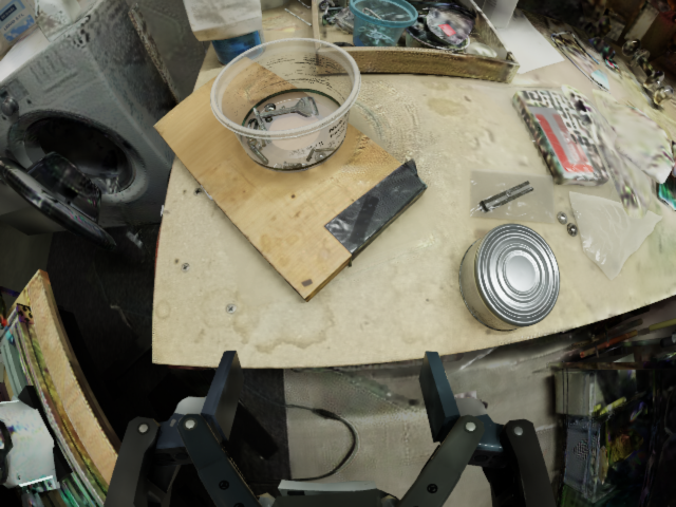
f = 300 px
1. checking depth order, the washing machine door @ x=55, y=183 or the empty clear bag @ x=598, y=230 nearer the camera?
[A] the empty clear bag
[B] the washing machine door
A
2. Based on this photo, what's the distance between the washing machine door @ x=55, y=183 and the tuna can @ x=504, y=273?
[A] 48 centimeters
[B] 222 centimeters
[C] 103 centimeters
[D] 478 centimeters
C
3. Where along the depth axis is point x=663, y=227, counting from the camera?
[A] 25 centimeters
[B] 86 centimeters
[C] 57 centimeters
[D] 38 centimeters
A
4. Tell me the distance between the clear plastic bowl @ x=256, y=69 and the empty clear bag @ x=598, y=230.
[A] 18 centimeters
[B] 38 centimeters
B
